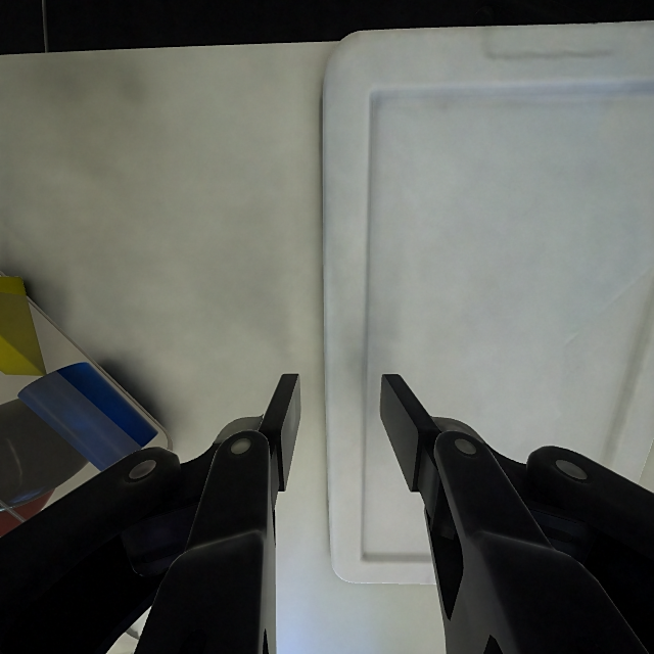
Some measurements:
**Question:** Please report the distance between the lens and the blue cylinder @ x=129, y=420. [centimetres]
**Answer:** ~12.6 cm

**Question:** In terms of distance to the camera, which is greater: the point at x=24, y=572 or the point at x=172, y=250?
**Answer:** The point at x=172, y=250

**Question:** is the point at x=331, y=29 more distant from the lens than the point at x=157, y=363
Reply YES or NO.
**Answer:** YES

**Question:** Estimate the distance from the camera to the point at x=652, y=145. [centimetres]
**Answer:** ~10.2 cm

